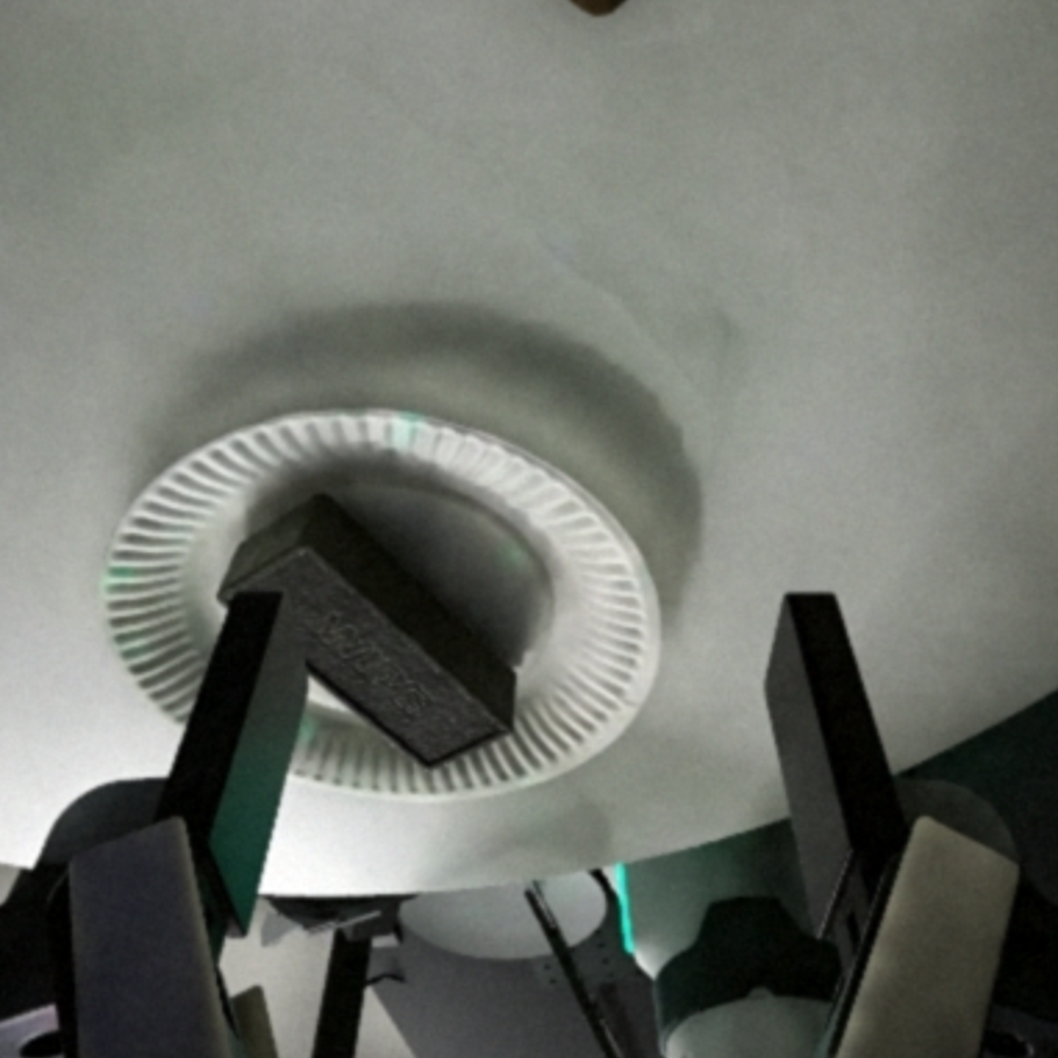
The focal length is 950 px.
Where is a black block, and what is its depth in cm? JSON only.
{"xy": [431, 656], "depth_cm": 36.7}
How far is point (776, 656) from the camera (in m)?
0.134
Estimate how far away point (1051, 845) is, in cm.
73.7
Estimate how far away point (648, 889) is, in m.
0.592
